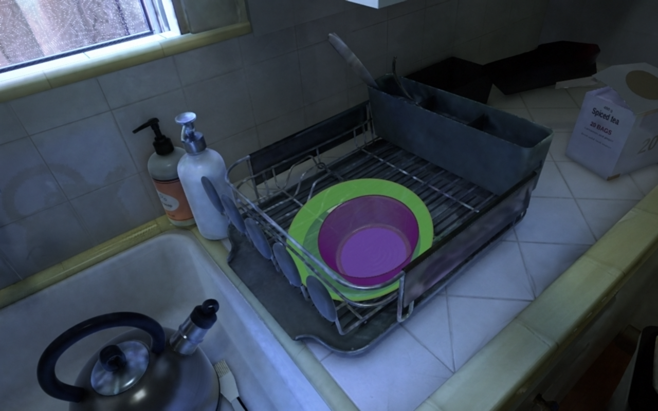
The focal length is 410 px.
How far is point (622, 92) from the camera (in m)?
0.65
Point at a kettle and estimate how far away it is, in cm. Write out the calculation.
Position in the image: (127, 364)
Endpoints: (110, 395), (130, 341)
Apparent span = sqrt((130 - 110)^2 + (395 - 341)^2) = 58 px
Actual span ≈ 7.2 cm
Depth = focal length * actual span / apparent span = 410 * 7.2 / 58 = 50.9 cm
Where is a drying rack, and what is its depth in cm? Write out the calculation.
Position in the image: (468, 164)
Endpoints: (250, 291), (479, 102)
Apparent span = sqrt((479 - 250)^2 + (291 - 102)^2) = 297 px
Actual span ≈ 43.7 cm
Depth = focal length * actual span / apparent span = 410 * 43.7 / 297 = 60.3 cm
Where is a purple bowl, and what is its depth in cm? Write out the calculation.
Position in the image: (339, 235)
Endpoints: (335, 271), (403, 203)
Apparent span = sqrt((403 - 335)^2 + (271 - 203)^2) = 96 px
Actual span ≈ 11.8 cm
Depth = focal length * actual span / apparent span = 410 * 11.8 / 96 = 50.4 cm
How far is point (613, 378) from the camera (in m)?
1.36
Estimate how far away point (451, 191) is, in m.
0.66
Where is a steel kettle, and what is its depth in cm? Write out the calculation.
Position in the image: (190, 376)
Endpoints: (38, 361), (210, 361)
Apparent span = 210 - 38 = 172 px
Actual span ≈ 21.5 cm
Depth = focal length * actual span / apparent span = 410 * 21.5 / 172 = 51.2 cm
